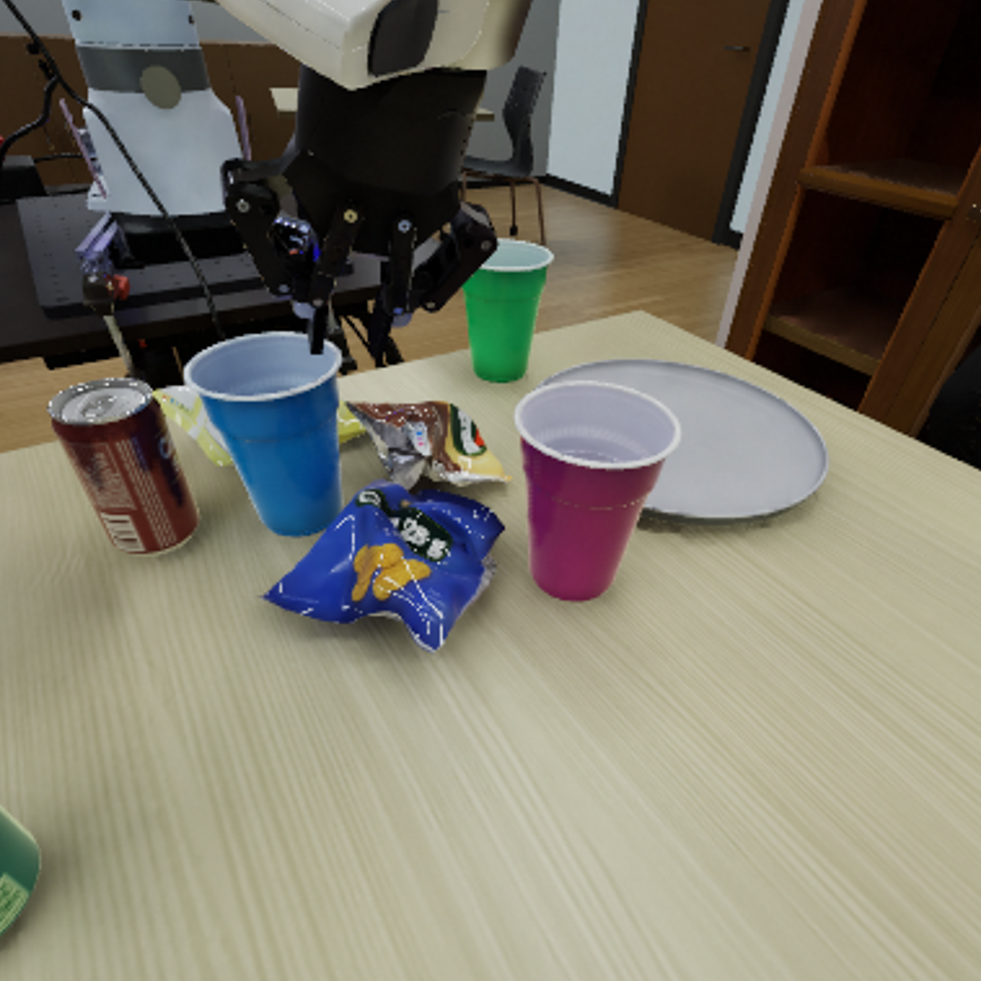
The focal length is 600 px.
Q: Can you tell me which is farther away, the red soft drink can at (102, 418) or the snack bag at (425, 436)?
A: Comparing the snack bag at (425, 436) and the red soft drink can at (102, 418), the more distant object is the snack bag.
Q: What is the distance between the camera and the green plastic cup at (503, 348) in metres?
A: As far as I can tell, the green plastic cup at (503, 348) is 0.590 m from the camera.
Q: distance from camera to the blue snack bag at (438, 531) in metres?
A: The depth of the blue snack bag at (438, 531) is 0.385 m.
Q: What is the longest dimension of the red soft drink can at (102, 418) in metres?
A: From one end to the other, the red soft drink can at (102, 418) is roughly 0.114 m.
